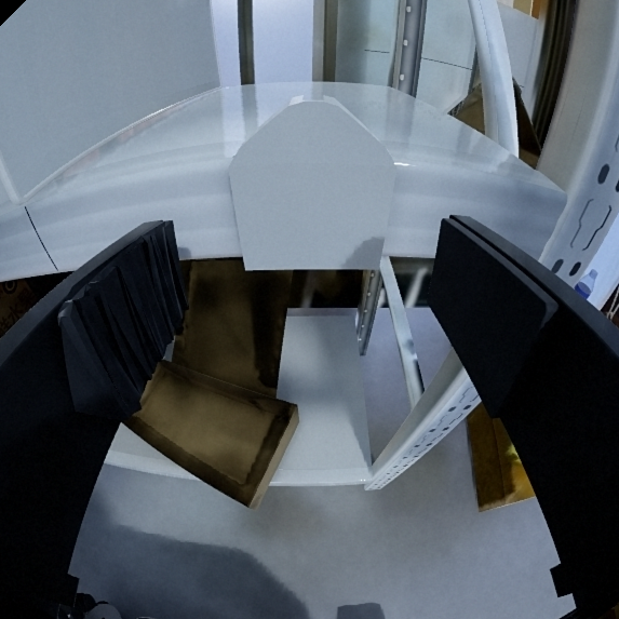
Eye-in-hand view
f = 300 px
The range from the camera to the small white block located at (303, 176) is 10.1 cm.
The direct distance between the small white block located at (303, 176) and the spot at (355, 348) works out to 69.5 cm.
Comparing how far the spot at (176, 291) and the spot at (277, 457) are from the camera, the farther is the spot at (277, 457).
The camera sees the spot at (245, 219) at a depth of 11.4 cm.
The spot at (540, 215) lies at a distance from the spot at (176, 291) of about 15.6 cm.
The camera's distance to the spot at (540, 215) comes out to 10.9 cm.
